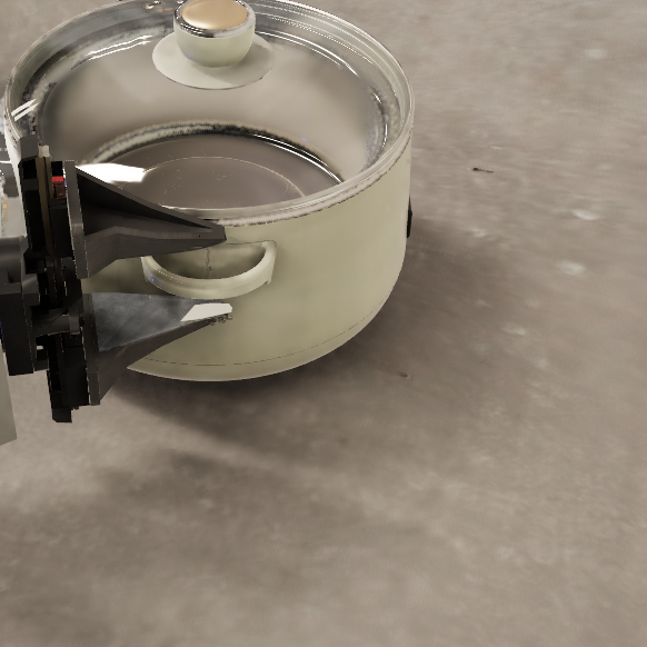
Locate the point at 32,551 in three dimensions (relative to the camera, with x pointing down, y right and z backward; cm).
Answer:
(11.9, -15.1, -64.2)

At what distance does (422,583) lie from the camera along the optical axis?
0.643m

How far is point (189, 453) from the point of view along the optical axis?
69.9cm

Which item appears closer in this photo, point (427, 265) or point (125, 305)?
point (125, 305)

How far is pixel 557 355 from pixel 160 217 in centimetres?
29.2

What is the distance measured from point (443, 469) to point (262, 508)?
0.106m

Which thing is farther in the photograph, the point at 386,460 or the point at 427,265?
the point at 427,265

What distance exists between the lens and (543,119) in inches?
38.49

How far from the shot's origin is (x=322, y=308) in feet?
2.300

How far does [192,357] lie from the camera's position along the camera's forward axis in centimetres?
69.5

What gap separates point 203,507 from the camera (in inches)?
26.41

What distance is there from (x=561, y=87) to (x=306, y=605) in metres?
0.553

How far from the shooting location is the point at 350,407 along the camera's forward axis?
2.405 feet

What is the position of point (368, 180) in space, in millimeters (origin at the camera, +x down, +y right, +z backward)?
(-78, 25, -673)

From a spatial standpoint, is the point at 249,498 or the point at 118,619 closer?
the point at 118,619

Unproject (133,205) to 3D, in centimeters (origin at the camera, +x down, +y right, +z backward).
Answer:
(-5.8, -9.3, -60.7)

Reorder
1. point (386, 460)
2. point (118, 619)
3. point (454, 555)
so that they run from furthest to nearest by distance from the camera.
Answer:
point (386, 460) → point (454, 555) → point (118, 619)

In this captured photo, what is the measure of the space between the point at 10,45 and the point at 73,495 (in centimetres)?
48.3

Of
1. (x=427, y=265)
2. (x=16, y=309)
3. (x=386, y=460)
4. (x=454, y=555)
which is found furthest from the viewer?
(x=427, y=265)

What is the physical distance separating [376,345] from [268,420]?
9.5 cm

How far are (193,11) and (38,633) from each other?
34.0cm

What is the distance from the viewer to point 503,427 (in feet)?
2.390

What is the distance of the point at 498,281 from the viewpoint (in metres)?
0.827
